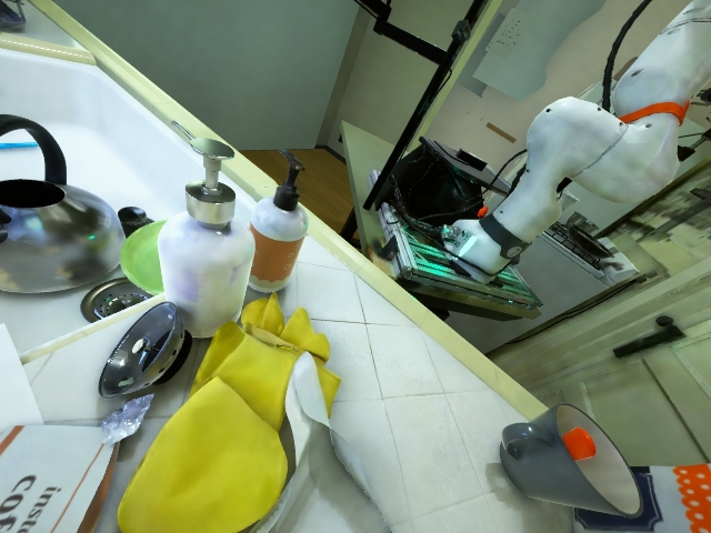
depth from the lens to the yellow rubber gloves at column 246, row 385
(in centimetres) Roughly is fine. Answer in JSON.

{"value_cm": 22}

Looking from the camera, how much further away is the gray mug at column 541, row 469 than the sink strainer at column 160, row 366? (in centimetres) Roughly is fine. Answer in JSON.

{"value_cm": 7}

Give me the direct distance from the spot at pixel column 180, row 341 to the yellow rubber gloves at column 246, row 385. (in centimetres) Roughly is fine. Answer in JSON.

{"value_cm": 7}

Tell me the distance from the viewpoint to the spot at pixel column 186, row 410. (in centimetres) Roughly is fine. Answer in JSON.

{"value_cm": 18}

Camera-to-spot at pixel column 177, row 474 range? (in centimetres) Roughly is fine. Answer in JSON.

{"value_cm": 16}

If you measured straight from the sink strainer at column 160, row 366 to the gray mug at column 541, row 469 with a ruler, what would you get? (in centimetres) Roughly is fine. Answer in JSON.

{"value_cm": 40}

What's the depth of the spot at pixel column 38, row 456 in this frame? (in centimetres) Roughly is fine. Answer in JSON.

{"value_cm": 16}

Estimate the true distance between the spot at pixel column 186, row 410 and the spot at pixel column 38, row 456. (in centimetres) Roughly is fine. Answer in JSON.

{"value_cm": 9}

